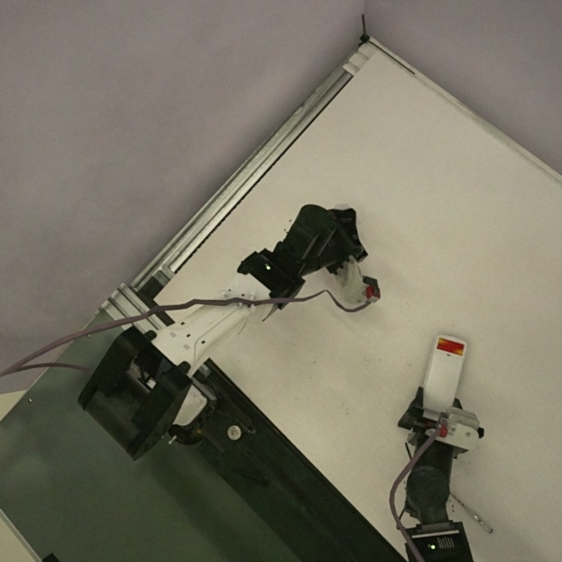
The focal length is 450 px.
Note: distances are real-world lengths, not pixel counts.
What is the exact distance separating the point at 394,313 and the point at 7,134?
674mm

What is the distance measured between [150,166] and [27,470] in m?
0.69

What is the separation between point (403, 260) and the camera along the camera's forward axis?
865 mm

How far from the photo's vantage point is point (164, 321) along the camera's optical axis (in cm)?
93.8

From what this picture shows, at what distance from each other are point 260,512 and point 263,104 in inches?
30.91

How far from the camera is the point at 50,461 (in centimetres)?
92.5

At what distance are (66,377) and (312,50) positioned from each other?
83.2 centimetres

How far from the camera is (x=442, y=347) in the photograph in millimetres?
790

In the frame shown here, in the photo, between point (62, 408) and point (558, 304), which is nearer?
point (558, 304)

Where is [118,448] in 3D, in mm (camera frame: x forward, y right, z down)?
(907, -331, 342)

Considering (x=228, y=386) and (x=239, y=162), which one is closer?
(x=228, y=386)

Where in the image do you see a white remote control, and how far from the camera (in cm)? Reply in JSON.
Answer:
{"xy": [443, 379], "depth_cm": 77.8}

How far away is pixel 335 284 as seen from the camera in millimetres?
881

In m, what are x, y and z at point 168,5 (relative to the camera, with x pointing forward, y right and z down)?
(0.528, -0.133, -0.327)

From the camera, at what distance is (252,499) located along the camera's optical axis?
855mm

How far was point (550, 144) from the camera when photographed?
2.656 ft

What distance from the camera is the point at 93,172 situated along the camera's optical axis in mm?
637

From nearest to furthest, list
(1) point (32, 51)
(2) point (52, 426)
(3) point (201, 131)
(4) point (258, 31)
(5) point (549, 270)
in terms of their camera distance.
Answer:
1. (1) point (32, 51)
2. (4) point (258, 31)
3. (3) point (201, 131)
4. (5) point (549, 270)
5. (2) point (52, 426)
